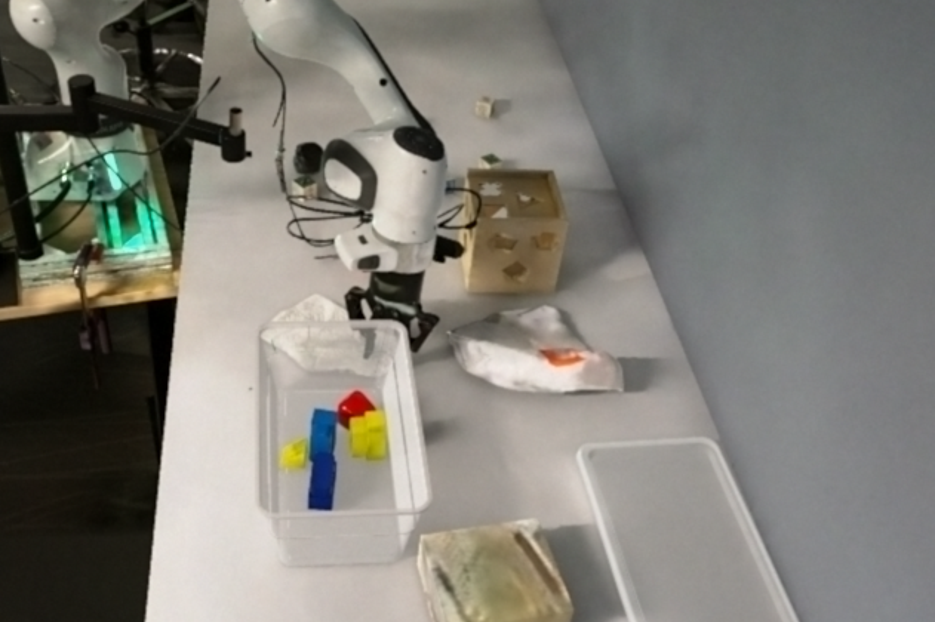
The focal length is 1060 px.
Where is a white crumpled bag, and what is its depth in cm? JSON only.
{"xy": [519, 336], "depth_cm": 160.3}
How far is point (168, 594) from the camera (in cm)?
123.3
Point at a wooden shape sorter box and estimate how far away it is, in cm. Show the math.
Position in the image: (526, 236)
Opposite edges: (511, 291), (515, 169)
Size in the image = sqrt((515 - 511)^2 + (291 - 169)^2) = 122 px
Real size: about 19.6 cm
Depth = focal length * real size / size in the image = 1060 * 19.6 / 122 = 170.3 cm
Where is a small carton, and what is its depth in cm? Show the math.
Position in the image: (504, 572)
Opposite edges: (426, 599), (559, 575)
Size in the image = sqrt((559 - 426)^2 + (599 - 575)^2) = 135 px
Real size: about 15.6 cm
Depth = focal length * real size / size in the image = 1060 * 15.6 / 135 = 122.5 cm
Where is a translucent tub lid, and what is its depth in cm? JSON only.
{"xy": [694, 619], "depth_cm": 125.4}
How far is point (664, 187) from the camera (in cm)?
168.7
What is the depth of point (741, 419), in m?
1.413
